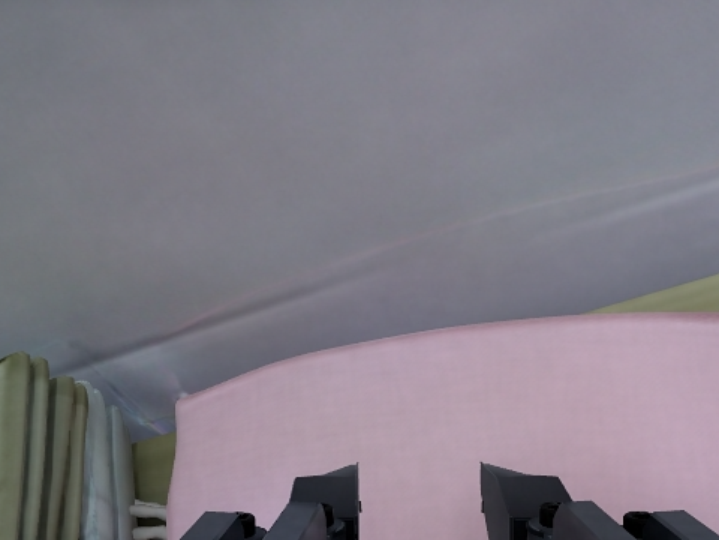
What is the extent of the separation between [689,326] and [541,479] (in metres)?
0.13

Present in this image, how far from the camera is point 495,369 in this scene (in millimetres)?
319

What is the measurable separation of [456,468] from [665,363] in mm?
72

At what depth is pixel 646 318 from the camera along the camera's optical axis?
0.31 meters

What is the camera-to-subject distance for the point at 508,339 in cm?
32.1

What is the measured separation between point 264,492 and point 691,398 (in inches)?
5.55

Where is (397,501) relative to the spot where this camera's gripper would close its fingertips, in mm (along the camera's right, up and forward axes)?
(-1, -27, 85)

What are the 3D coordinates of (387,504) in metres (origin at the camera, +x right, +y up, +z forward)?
(0.009, -0.075, 0.315)

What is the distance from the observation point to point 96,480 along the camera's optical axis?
351mm

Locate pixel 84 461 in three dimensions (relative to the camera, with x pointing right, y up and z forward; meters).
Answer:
(-0.099, -0.069, 0.349)

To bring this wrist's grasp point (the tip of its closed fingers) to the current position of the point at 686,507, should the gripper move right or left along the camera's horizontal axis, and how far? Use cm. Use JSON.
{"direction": "right", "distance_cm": 8.1}

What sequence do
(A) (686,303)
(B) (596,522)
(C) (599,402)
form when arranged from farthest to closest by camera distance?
(A) (686,303)
(C) (599,402)
(B) (596,522)

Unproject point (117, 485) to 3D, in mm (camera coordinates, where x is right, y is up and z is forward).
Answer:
(-93, -83, 375)

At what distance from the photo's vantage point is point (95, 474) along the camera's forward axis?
1.153 ft

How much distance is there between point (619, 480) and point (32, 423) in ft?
0.62

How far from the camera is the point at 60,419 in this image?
33.5cm

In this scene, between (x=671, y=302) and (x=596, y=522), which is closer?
(x=596, y=522)

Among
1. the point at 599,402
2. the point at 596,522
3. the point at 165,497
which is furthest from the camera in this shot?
the point at 165,497

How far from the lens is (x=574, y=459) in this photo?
0.988 ft

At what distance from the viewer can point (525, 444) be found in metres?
0.31

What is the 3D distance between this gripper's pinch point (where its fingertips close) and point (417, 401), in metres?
0.10

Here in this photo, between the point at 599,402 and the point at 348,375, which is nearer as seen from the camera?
the point at 599,402

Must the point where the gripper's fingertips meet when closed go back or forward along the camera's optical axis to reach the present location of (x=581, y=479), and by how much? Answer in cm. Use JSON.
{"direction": "forward", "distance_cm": 7.0}

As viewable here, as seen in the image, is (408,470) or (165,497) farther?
(165,497)

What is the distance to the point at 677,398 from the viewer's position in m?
0.30

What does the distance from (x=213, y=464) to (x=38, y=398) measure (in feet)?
0.21
